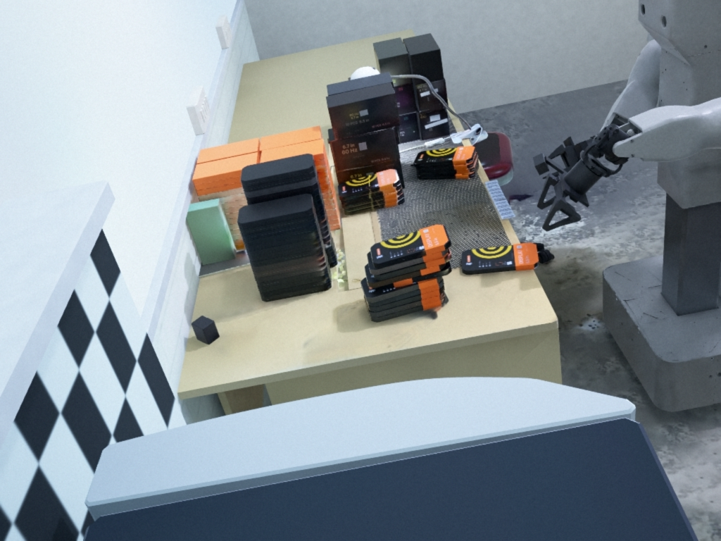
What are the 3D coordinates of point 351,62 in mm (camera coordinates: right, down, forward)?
(-38, -888, 3125)

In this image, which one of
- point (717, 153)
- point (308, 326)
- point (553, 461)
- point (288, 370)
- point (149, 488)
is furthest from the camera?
point (717, 153)

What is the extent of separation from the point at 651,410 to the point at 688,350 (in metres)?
0.268

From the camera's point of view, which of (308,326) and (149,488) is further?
(308,326)

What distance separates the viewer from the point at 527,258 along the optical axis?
5.366 ft

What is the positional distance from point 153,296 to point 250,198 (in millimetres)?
355

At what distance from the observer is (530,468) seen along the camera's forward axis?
609mm

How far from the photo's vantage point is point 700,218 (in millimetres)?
1972

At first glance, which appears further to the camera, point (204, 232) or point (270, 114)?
point (270, 114)

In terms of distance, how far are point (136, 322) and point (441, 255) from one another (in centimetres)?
70.4

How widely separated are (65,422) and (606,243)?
256.9cm

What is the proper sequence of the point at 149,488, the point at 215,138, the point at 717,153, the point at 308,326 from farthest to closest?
the point at 215,138 → the point at 717,153 → the point at 308,326 → the point at 149,488

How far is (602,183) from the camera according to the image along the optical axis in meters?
3.364

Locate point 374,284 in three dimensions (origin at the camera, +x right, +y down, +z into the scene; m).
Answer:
(0.029, 0.029, 1.533)

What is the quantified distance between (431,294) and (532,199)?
1.955 m

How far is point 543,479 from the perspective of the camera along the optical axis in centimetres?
59.8

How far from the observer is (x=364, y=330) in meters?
1.554

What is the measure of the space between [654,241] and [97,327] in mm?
2524

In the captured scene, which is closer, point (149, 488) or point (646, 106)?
point (149, 488)

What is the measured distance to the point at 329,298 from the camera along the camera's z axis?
167.7cm

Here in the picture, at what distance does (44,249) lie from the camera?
2.639 ft

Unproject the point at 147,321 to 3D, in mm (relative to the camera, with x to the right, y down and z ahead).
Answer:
(-394, 94, 1355)

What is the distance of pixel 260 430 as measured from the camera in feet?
2.317
